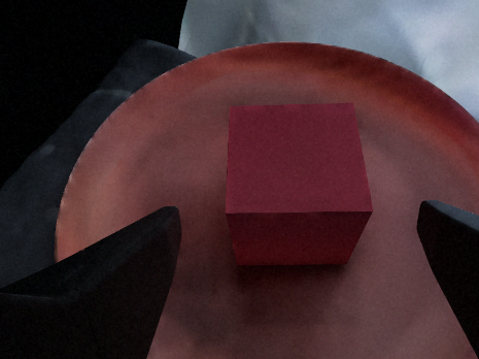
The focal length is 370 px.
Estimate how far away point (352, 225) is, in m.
0.132
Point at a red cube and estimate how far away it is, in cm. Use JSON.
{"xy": [281, 198], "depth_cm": 12.7}
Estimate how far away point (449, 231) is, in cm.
9.3
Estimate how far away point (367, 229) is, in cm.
17.5
